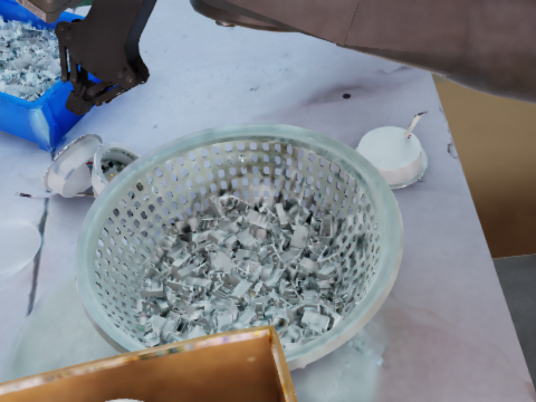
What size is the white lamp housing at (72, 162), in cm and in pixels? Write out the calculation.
True size ≈ 6.0 cm
Endpoints: (64, 196), (78, 137)
Size in the image = √((78 - 64)² + (196 - 137)²) = 61 px
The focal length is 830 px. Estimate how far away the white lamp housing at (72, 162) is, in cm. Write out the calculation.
Distance = focal length × true size / size in the image = 830 × 6.0 / 61 = 81.6 cm
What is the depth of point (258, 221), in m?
0.735
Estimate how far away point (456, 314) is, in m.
0.688
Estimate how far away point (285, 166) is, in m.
0.731
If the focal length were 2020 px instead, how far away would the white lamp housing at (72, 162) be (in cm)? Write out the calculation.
Distance = focal length × true size / size in the image = 2020 × 6.0 / 61 = 198.7 cm
